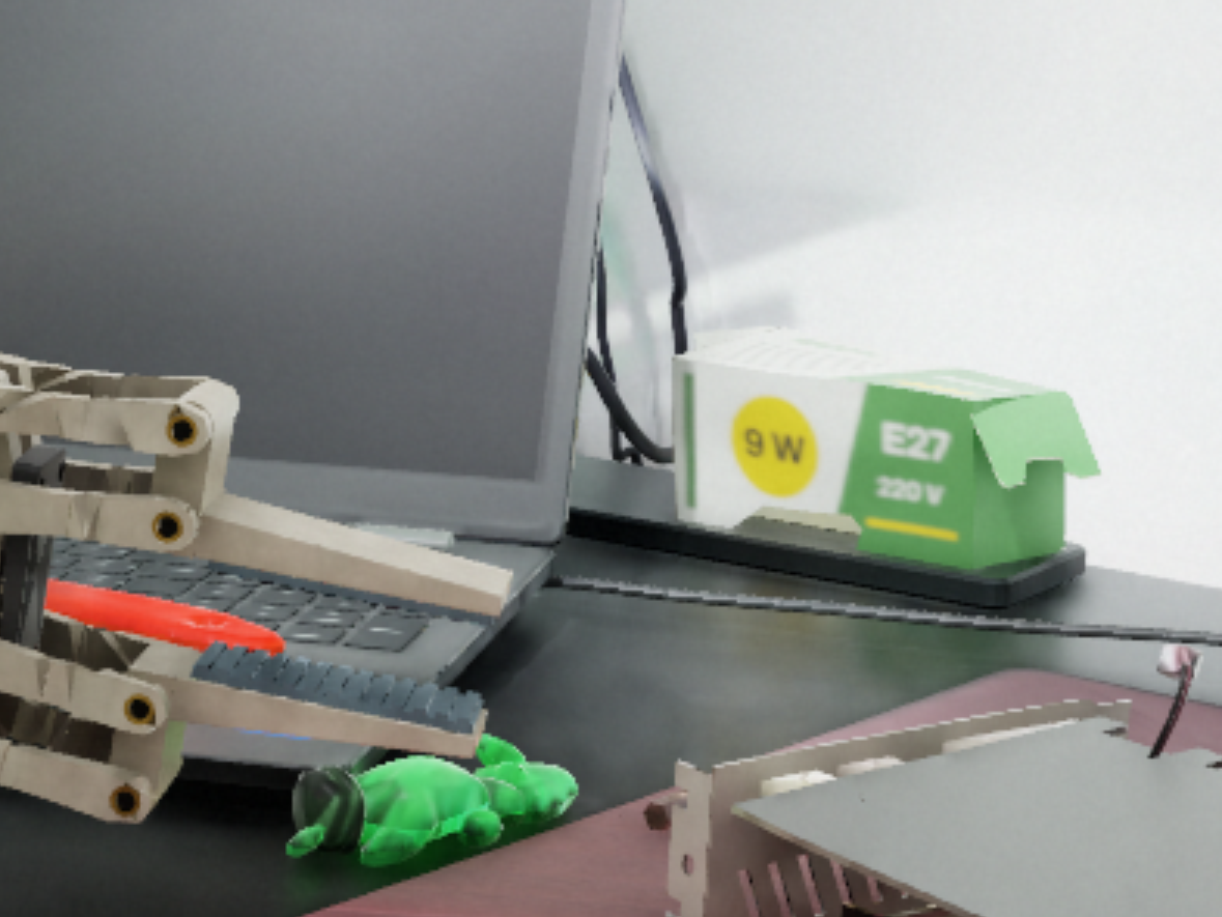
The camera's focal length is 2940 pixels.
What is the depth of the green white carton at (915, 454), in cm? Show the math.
Actual span ≈ 13.0 cm
Edges: (671, 413), (1066, 480)
Apparent span = √((1066 − 671)² + (480 − 413)²) = 401 px
Depth = focal length × actual span ÷ apparent span = 2940 × 13.0 ÷ 401 = 95.3 cm
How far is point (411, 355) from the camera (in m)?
0.914
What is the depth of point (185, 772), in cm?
68.0
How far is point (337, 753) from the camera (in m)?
0.681
